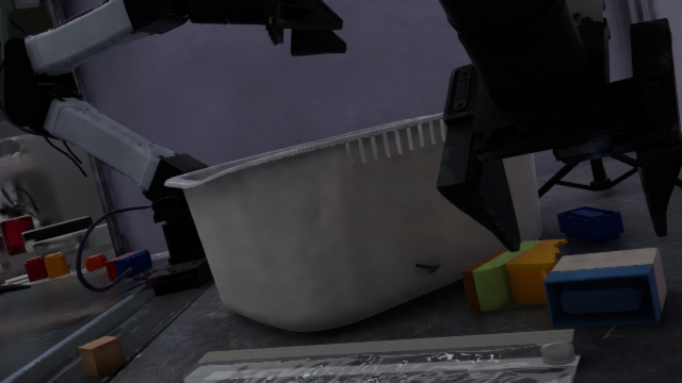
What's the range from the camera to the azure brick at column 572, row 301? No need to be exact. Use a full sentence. The range from the camera to the azure brick at column 572, row 301 is 42 centimetres.
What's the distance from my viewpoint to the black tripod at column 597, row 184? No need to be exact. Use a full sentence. The camera is separated from the black tripod at column 597, row 184 by 82 centimetres.
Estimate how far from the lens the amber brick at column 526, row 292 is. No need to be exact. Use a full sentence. The camera depth at the amber brick at column 526, row 292 is 48 centimetres.
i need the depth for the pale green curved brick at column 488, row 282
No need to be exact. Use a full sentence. The image puts the pale green curved brick at column 488, row 282 at a depth of 49 centimetres.
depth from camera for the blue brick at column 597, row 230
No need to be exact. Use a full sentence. The blue brick at column 597, row 230 appears at a camera distance of 60 centimetres.
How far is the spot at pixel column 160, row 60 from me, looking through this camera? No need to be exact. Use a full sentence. Seen from the camera, the spot at pixel column 160, row 60 lies at a depth of 124 centimetres.
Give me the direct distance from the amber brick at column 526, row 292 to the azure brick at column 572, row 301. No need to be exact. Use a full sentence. A straight line from the amber brick at column 526, row 292 to the azure brick at column 572, row 301 would be 7 centimetres long.
